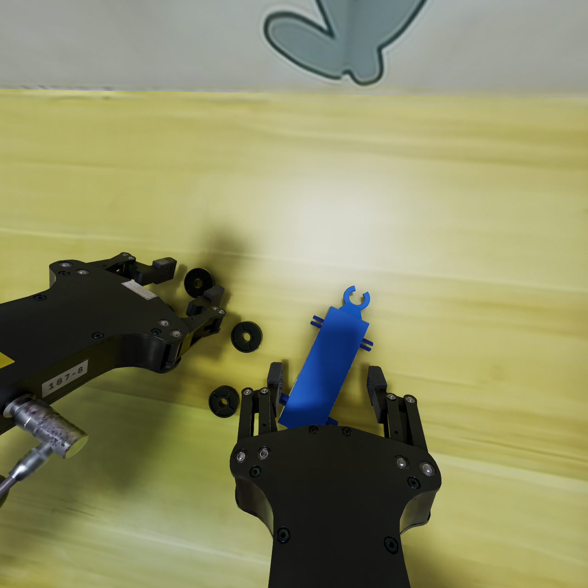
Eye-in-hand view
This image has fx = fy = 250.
Pick the nearer of the spot at pixel <119, 314> and the black wheel located at <194, 276>. Reply in plain English. Answer: The spot at pixel <119, 314>, I think.
I want to know how far the spot at pixel <43, 440> is from the camera. Reply in plain English. Answer: About 88 mm.
Let me know the depth of the spot at pixel <347, 440>. Reply in plain English. Answer: 119 mm.
Report the point-to-point distance between the black wheel located at <194, 276> and the spot at pixel <221, 397>. Reply in plain English. Answer: Approximately 108 mm.
What's the depth of the spot at pixel <385, 442> in this frame? Reply in plain English. Answer: 118 mm from the camera.
Q: distance between the spot at pixel <43, 440> and the spot at pixel <347, 440>? Reply in plain English. Answer: Estimated: 118 mm.
What depth would a depth sensor at the camera report for the spot at pixel <221, 397>? Reply in plain English. Answer: Depth: 222 mm.
